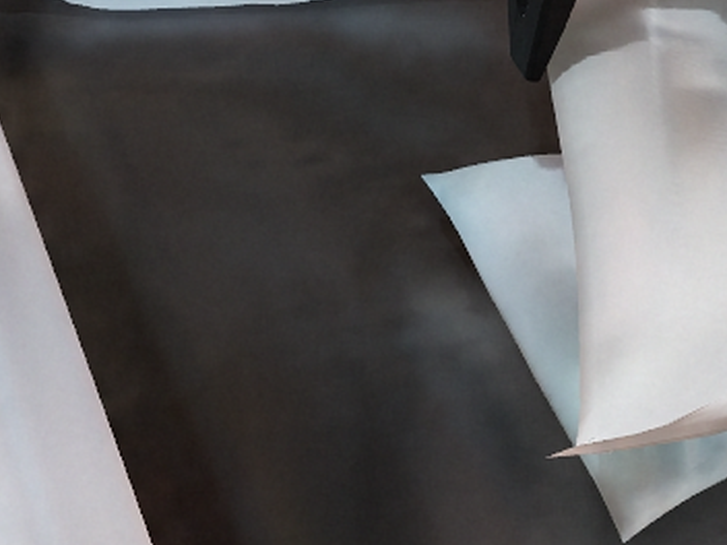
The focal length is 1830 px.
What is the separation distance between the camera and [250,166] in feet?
1.740

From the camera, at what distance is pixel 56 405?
0.264 metres

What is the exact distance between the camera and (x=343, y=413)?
0.445 m

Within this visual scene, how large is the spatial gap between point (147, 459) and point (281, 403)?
0.126ft

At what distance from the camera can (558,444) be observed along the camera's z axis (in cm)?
44.3

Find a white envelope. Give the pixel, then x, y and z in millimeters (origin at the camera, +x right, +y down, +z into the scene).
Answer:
[713, 133], at (80, -32, 417)

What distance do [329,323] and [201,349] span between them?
0.035 meters

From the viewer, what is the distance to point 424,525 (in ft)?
1.364

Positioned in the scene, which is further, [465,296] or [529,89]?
[529,89]

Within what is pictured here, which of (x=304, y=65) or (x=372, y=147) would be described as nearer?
(x=372, y=147)

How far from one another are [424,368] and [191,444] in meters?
0.066

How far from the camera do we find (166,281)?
481mm

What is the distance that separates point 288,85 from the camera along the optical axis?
57.0cm

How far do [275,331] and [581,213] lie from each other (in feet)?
0.331

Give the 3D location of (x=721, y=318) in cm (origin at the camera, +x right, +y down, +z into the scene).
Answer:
(7.2, 0.9, 36.7)

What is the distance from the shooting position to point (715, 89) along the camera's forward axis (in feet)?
1.427

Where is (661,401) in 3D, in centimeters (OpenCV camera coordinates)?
(5.8, 2.5, 35.2)
